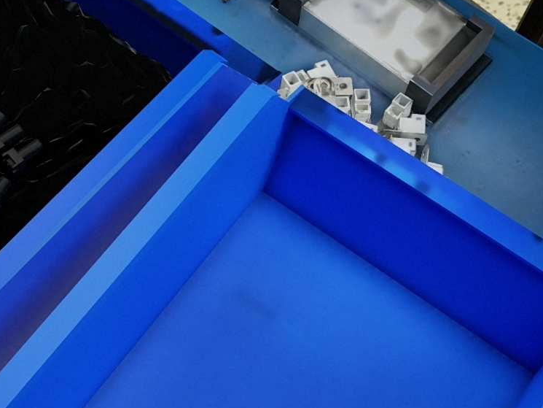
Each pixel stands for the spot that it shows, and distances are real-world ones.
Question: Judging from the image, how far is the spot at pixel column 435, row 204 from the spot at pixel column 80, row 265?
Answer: Best guess: 196 millimeters.

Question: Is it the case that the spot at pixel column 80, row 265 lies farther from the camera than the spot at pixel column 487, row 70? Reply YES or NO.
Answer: NO.

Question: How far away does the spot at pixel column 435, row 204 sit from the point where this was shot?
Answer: The camera is 565 millimeters from the spot at pixel column 435, row 204.

